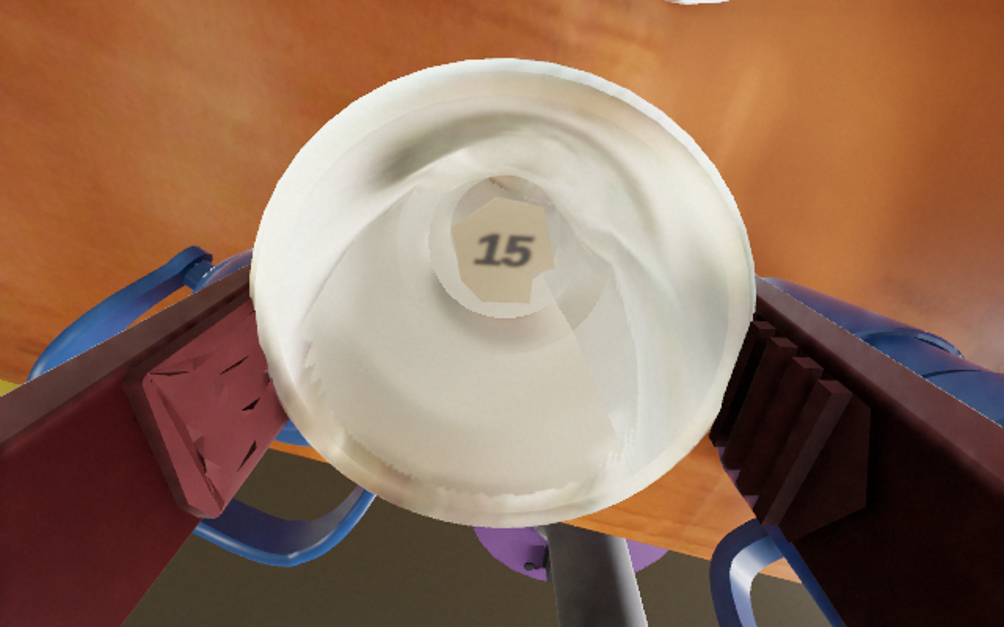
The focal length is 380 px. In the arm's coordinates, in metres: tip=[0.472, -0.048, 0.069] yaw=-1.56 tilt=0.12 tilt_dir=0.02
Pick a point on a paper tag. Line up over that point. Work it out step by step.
Paper tag: at (509, 245)
Spot straight below the gripper: (505, 253)
Error right in the image ≈ 0.001 m
Error up in the image ≈ 0.003 m
Image right, in the arm's axes = (cos(yaw), sin(yaw)) = (cos(-1.56), sin(-1.56)) = (0.011, -1.000)
Image up, in the arm's axes = (-sin(yaw), cos(yaw)) = (1.000, 0.011)
Move = error right × image right + error up × image up = 0.001 × (0.011, -1.000) + 0.003 × (1.000, 0.011) = (0.003, -0.001) m
Target = tip + move = (0.472, -0.048) + (0.003, -0.001) = (0.475, -0.049) m
Length of the move = √(0.003² + (-0.001)²) = 0.003 m
Lined up already (within 0.02 m)? 0.003 < 0.02, so yes
